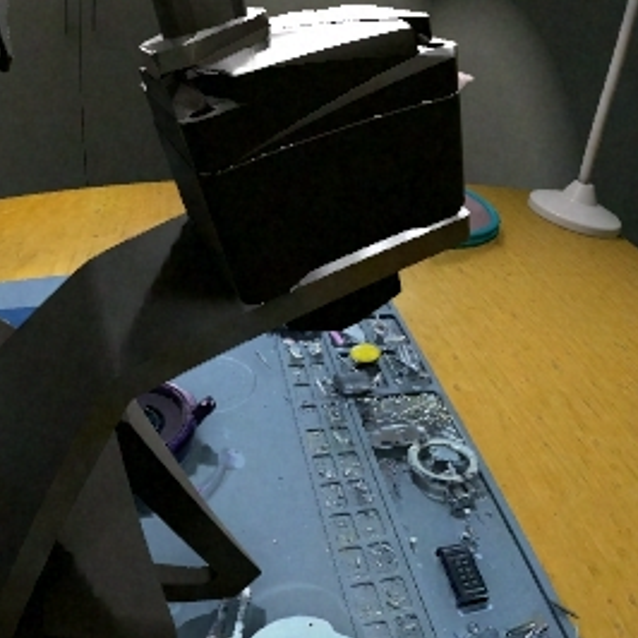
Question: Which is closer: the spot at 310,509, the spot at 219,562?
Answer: the spot at 219,562

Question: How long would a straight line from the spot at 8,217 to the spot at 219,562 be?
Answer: 38.9 cm

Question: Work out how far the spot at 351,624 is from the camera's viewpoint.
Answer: 14.8 cm

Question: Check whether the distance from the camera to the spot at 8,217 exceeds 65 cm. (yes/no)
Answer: no

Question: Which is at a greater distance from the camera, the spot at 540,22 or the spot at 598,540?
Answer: the spot at 540,22

